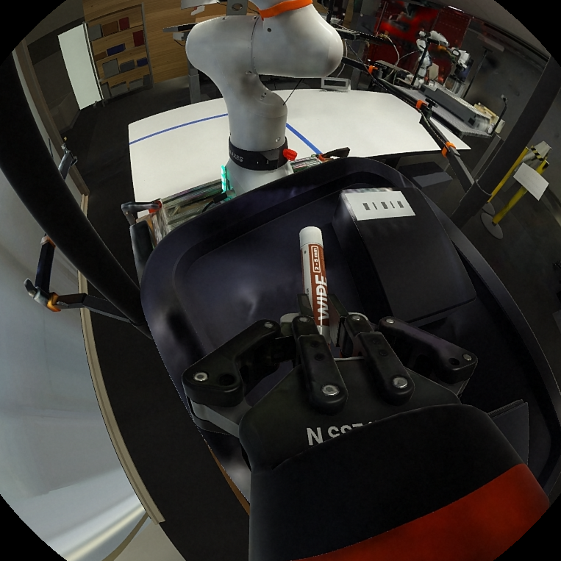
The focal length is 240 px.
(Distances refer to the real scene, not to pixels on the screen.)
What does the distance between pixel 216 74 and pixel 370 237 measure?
34.2cm

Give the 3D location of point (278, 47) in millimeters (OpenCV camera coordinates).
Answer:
(-3, -320, 224)

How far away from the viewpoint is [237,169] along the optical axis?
437 millimetres

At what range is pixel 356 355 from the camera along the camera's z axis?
10.6cm

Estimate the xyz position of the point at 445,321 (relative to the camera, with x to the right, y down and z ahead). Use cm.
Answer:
(19.3, 4.8, 23.6)

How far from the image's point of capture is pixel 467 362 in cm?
8.2

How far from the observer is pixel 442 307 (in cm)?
18.7

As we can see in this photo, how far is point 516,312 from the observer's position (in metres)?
0.217

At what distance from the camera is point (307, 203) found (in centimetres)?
30.4

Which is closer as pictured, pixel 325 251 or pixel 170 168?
pixel 325 251

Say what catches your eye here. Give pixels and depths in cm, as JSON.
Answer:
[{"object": "white marker", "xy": [315, 282], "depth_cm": 16.7}, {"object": "black box", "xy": [387, 241], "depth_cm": 21.6}]

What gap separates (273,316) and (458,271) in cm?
19.8

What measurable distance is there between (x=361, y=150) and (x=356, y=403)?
0.950m

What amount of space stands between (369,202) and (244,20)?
329 mm

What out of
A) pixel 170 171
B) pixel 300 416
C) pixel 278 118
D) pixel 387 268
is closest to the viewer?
pixel 300 416

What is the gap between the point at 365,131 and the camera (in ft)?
2.938

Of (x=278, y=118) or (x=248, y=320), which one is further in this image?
(x=278, y=118)

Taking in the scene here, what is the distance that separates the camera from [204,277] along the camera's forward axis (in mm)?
256
